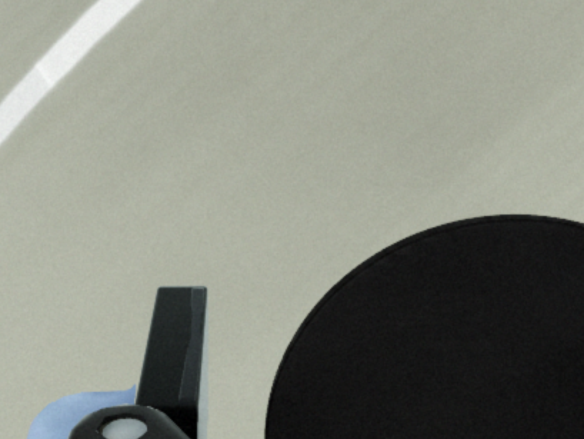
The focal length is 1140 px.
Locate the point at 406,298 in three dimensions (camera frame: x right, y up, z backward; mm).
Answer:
(13, -9, -133)

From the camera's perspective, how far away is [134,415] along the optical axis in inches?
4.66

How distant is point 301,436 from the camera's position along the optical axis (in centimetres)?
13.8

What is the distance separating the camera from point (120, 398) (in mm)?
133

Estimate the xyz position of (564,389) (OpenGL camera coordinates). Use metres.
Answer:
(0.032, -0.020, -0.137)

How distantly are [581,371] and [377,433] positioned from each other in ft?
0.081

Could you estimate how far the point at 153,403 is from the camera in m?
0.126

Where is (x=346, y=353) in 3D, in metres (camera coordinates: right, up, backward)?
(0.006, -0.016, -0.135)

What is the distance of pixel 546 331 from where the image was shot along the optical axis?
13.4 centimetres

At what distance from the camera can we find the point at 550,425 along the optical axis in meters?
0.138

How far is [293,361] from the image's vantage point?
0.135 m

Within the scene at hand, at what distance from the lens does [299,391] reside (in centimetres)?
13.6

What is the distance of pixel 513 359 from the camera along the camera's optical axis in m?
0.135
